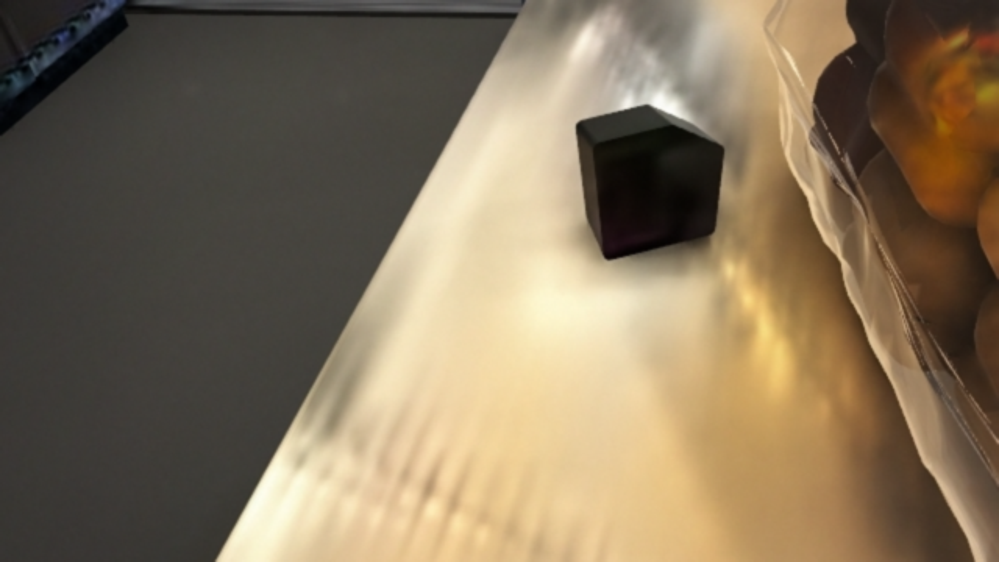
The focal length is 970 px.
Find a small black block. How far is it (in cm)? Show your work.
Position in the image: (629, 195)
Opposite edges: (584, 192), (724, 159)
Size in pixels = sqrt((724 - 584)^2 + (192 - 159)^2) = 144 px
True size ≈ 3.9 cm
Distance from the camera = focal length * true size / size in pixels = 970 * 3.9 / 144 = 26.3 cm
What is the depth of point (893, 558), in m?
0.190
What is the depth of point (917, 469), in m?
0.205
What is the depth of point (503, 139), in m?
0.319
